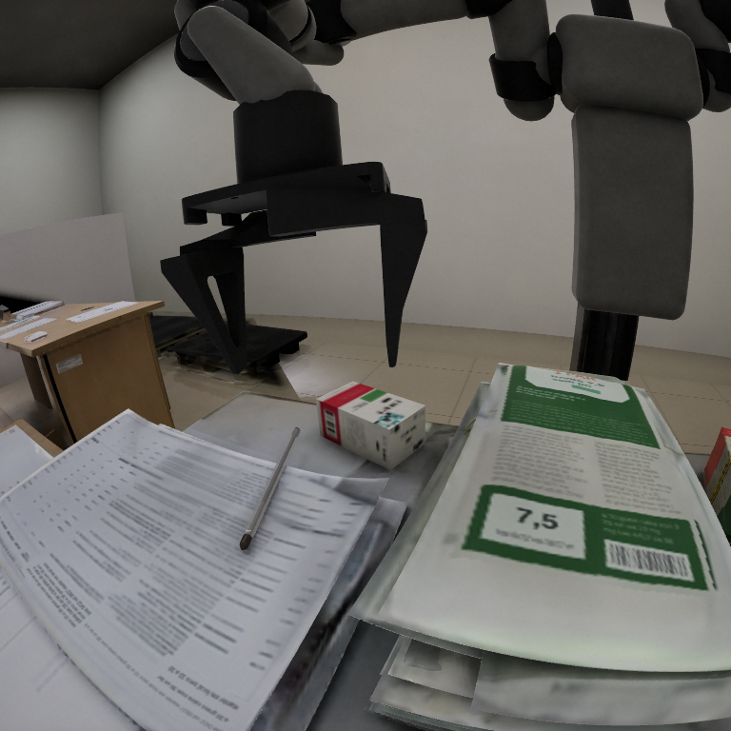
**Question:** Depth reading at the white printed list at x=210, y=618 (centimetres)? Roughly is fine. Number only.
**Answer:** 16

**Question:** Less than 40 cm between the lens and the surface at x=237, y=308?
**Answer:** yes

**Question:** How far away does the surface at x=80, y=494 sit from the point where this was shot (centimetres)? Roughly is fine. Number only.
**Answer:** 24

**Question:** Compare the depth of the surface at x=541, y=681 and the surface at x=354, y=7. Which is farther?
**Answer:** surface at x=354, y=7

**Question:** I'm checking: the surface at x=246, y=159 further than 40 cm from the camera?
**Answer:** no

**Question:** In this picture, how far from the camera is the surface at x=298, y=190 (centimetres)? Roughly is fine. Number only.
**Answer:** 15

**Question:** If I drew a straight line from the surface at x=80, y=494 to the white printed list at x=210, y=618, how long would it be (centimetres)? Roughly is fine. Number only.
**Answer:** 18

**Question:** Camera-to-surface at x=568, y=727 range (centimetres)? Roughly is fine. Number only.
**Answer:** 7

